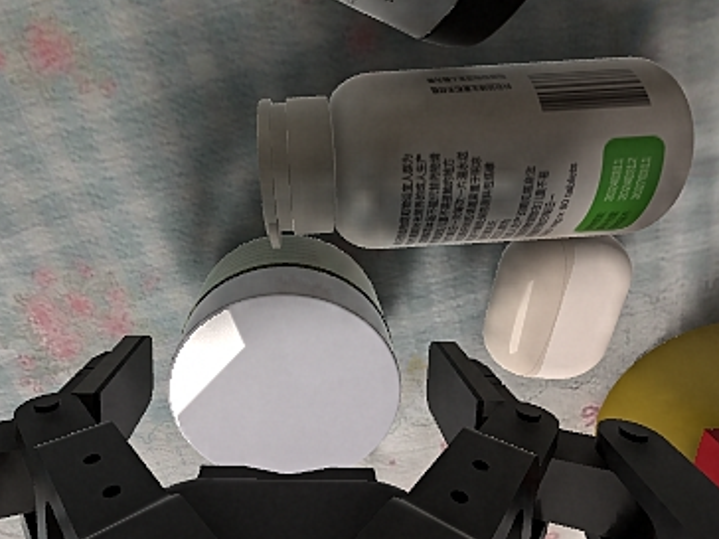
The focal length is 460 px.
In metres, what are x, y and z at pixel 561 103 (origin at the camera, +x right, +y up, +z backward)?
(0.046, 0.040, -0.109)

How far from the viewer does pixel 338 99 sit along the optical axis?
0.364ft

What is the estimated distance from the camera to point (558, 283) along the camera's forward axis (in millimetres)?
157

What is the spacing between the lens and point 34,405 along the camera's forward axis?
0.09 meters

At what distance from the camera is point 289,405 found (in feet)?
0.44

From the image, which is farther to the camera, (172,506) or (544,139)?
(544,139)

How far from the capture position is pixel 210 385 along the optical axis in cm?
12.8

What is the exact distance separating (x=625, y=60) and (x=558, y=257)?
0.194 ft

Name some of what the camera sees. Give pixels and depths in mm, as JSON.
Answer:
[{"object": "white pill bottle", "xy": [554, 147], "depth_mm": 109}, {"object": "jar", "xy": [322, 261], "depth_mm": 140}]

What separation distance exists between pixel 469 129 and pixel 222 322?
0.256 feet

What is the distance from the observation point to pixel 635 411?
195mm

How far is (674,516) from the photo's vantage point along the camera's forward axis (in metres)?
0.08

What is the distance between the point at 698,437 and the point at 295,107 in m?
0.17

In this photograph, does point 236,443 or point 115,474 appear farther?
point 236,443

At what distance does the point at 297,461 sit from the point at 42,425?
7.6 centimetres

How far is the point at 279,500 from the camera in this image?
0.249 ft

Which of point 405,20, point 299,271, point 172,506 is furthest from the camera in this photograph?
point 299,271

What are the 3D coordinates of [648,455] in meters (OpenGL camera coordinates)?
(0.052, -0.033, -0.097)
